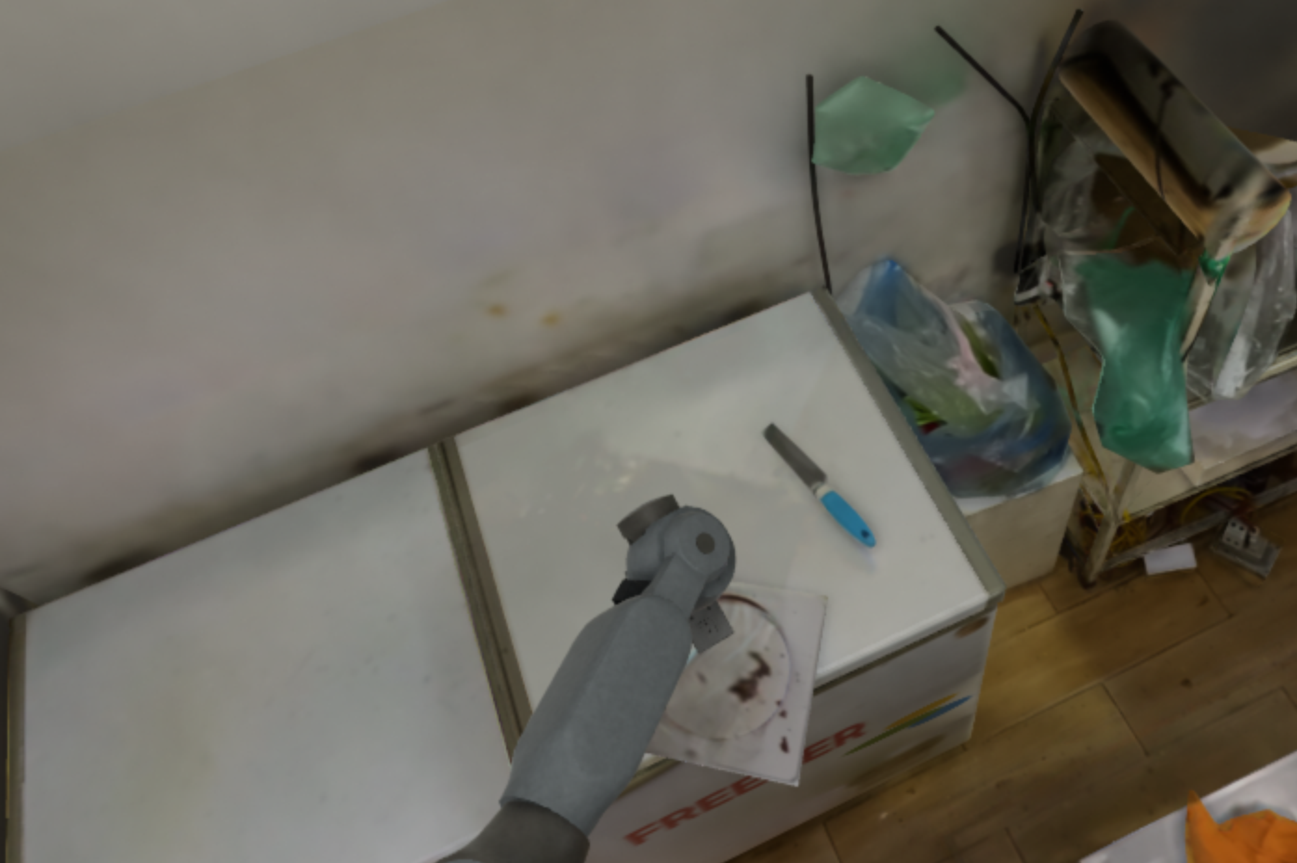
The longest measurement of the light brown rounded slab seen at (1227, 194) is around 0.3 meters.
The camera sees the blue handled knife at a depth of 1.3 meters.
Of the white freezer lid seen at (548, 586) and the light brown rounded slab seen at (1227, 194), the shallower in depth is the light brown rounded slab.
